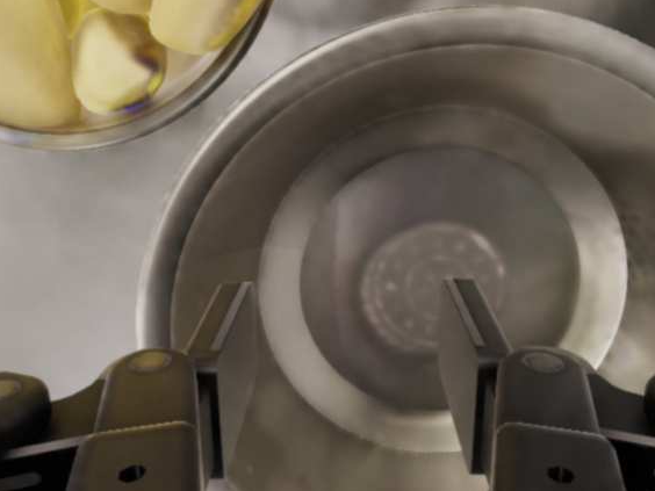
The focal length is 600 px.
farther from camera: the surface at (x=412, y=352) than the surface at (x=172, y=370)?

Yes

farther from camera: the surface at (x=553, y=158) than the surface at (x=135, y=409)?

Yes

farther from camera: the surface at (x=454, y=286) than the surface at (x=578, y=424)?

Yes

Camera distance of the surface at (x=436, y=130)? In cm, please.

25.6cm

Tell me the distance between the surface at (x=454, y=286) and the surface at (x=553, y=158). In cm, please.

16.0cm

